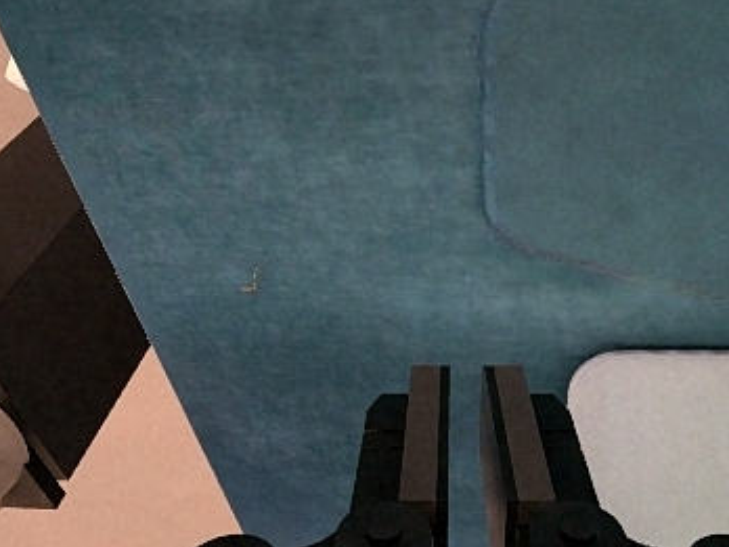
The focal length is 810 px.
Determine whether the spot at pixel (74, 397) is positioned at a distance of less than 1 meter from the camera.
yep
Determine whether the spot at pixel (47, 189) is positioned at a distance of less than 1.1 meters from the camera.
yep
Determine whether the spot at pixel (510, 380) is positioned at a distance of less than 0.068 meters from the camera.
nope
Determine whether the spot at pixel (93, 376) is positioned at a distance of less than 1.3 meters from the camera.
yep
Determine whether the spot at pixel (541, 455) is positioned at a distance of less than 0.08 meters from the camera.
nope
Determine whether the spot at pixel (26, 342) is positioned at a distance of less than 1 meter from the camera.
yep
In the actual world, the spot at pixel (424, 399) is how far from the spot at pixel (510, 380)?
~0.015 meters
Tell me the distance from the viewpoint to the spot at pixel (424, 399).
~0.130 meters
